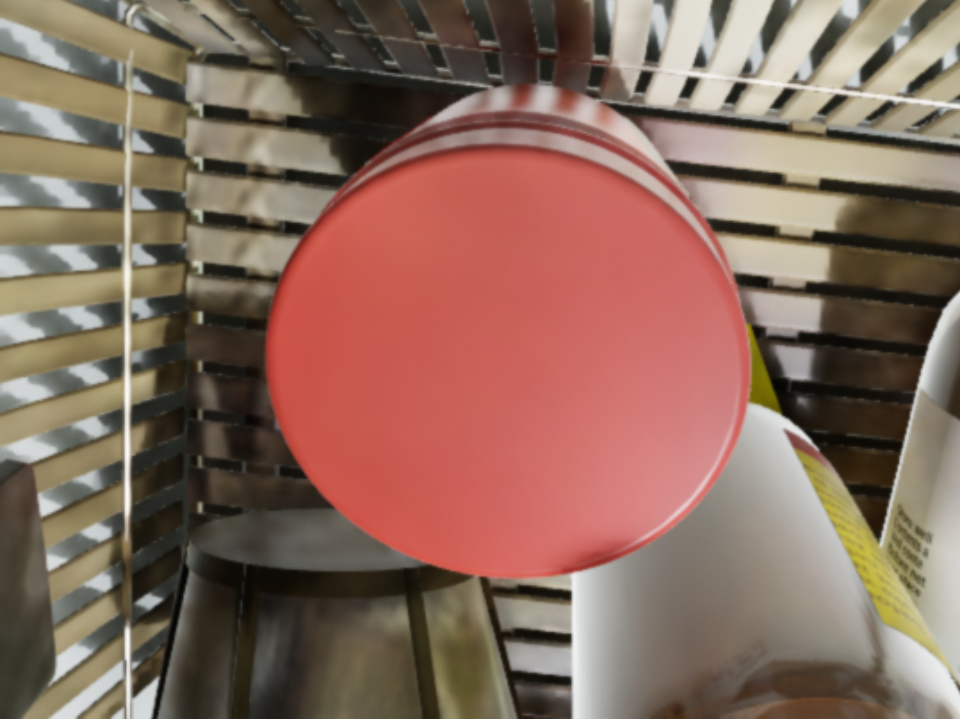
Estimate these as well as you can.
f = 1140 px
Is the point at (937, 230) found on the right side of the jaws from the camera's view?
Yep.

How far off is the point at (38, 86) from the hand's fingertips? I need it in centimetres.
16.4 centimeters.

Robot, is the point at (870, 509) under 36 centimeters from your finger tips?
Yep.

If the hand keeps moving straight where it points, how far until the fingertips are level with the point at (937, 230)? I need it in centimetres.
16.2 centimeters.

